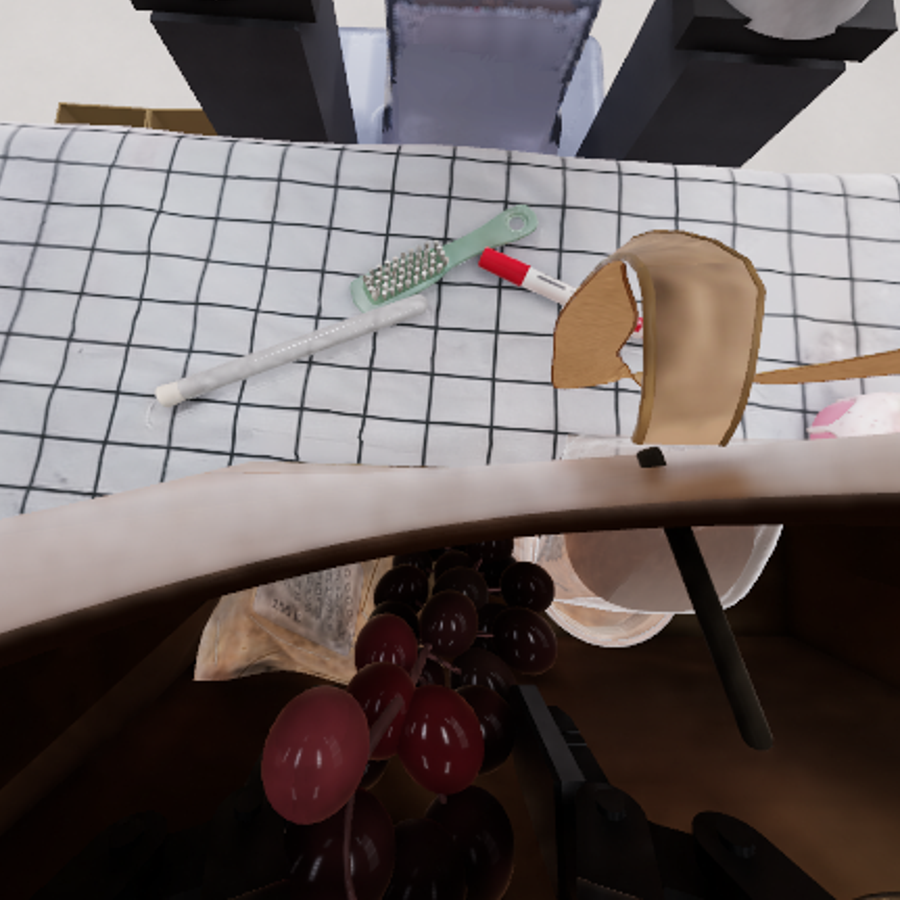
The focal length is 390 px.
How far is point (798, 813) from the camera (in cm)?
13.8
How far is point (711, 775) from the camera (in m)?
0.155
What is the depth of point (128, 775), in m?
0.151
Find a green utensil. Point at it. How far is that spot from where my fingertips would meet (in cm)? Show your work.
Where the fingertips would meet: pixel (424, 728), depth ≈ 11.0 cm
Green utensil: pixel (493, 234), depth ≈ 31.8 cm
Forward = object depth - fingertip depth = 31.8 - 11.0 = 20.8 cm
Right of the fingertips ≈ 6.1 cm
Down from the fingertips ≈ -22.6 cm
Total distance = √(forward² + right² + down²) = √(20.8² + 6.1² + (-22.6)²) = 31.3 cm
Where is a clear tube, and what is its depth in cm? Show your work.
Position in the image: (205, 381)
Edge pixels: (179, 391), (428, 301)
Size in pixels = √((428 - 179)² + (391 - 301)²) = 265 px
Physical size ≈ 19.4 cm
Distance = focal length · physical size / size in pixels = 390 · 19.4 / 265 = 28.6 cm
